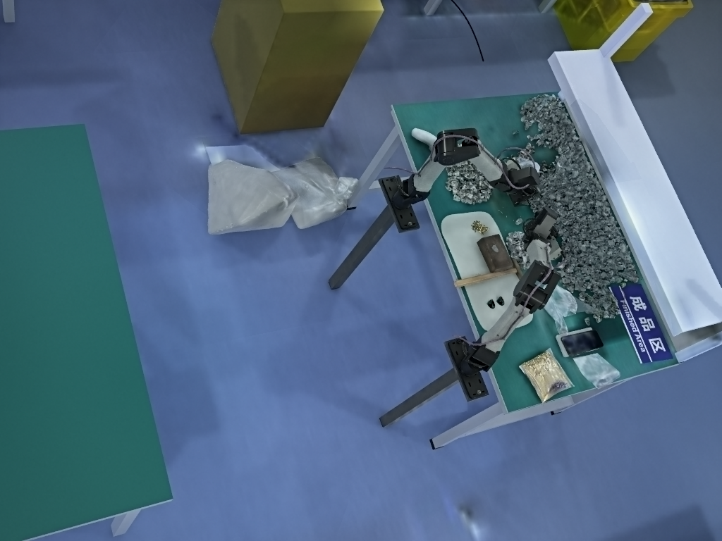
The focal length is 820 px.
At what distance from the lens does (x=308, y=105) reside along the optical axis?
3.610 metres

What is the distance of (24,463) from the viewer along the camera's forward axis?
2.126 metres

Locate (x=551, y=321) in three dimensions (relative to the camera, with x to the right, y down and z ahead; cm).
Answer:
(66.9, 18.0, 287.8)

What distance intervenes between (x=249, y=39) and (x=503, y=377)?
5.644 ft

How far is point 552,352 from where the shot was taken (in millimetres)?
2809

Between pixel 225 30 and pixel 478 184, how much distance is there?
1.410 metres

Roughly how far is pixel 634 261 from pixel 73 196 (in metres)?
2.034

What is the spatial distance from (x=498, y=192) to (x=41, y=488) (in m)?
1.835

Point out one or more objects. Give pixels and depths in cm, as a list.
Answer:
- hammer [489,276]: 284.3 cm
- blue finished area sign [654,340]: 299.8 cm
- white mat [468,260]: 286.0 cm
- crumpled clear plastic bag [563,299]: 292.0 cm
- black phone [574,343]: 284.5 cm

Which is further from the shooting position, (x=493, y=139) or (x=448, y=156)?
(x=493, y=139)

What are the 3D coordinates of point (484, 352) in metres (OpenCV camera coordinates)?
(0.388, 0.257, 2.560)

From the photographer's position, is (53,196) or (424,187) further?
(424,187)

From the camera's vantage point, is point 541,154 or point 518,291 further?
point 541,154

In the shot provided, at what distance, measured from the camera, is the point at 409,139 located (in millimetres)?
2998

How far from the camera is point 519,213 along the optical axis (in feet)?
9.941

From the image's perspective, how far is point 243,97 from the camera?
11.598ft

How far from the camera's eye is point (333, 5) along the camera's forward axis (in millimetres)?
3060

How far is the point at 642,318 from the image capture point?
302.2 centimetres
